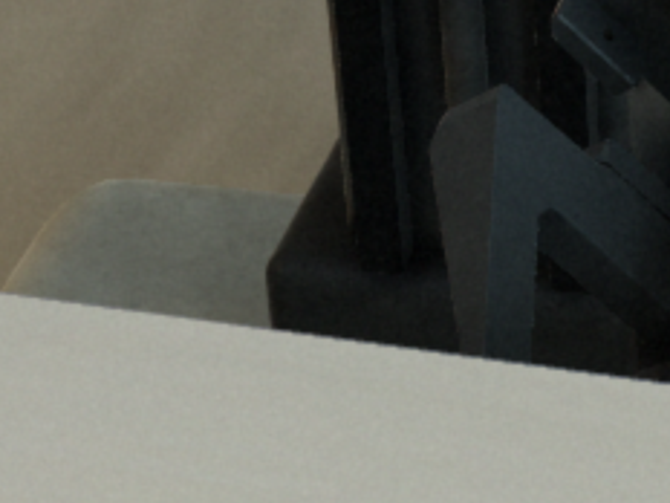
The real-world distance between the point at x=200, y=250 and the point at x=111, y=261 is approximately 0.1 feet.
The range from the camera to the point at x=111, y=261 is 5.0 feet.
From the viewpoint of this photo, the point at x=625, y=30 is 2.2 feet away.
The point at x=137, y=76 is at a depth of 6.6 feet.
The estimated depth of the point at x=633, y=183 from the camera is 2.2 feet.
Of the point at x=270, y=276 and the point at x=232, y=39, nearest the camera position is the point at x=270, y=276.
The Euclidean distance from the point at x=625, y=30 to the point at x=232, y=39 measures 4.6 feet.
